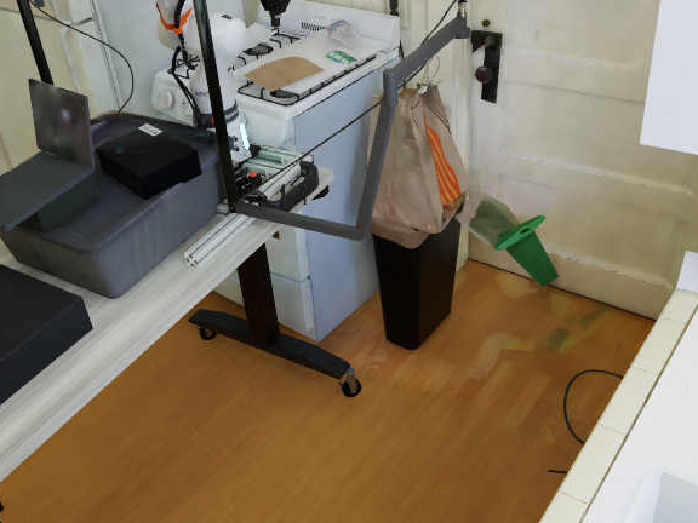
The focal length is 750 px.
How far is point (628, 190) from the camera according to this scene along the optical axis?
249.4 cm

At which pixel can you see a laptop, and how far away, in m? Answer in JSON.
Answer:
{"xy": [34, 188], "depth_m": 1.563}

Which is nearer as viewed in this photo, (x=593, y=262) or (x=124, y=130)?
(x=124, y=130)

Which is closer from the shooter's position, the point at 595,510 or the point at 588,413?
the point at 595,510

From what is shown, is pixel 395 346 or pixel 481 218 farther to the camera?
pixel 395 346

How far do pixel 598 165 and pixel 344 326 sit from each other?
40.83 inches

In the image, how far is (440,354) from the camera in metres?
2.640

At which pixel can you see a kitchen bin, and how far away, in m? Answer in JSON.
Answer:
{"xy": [406, 309], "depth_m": 2.538}

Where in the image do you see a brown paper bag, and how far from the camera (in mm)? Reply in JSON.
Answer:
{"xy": [281, 68], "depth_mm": 2296}

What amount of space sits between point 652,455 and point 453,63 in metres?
1.612

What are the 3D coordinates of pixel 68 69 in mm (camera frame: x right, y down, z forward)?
(-874, -599, 2293)

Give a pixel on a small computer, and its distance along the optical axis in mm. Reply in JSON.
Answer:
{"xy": [148, 171], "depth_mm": 1600}

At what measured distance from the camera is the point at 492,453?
228.9cm

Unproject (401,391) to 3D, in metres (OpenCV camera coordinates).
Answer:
(0.174, 0.433, 2.512)

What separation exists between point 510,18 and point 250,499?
5.553 ft

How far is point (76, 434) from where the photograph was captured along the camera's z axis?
2.455 metres

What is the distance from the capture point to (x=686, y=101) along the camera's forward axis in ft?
3.930

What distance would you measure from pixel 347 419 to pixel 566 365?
0.761 m

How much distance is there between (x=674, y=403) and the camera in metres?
1.247

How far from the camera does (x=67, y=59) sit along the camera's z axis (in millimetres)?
2268

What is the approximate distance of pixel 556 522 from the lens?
1087 millimetres
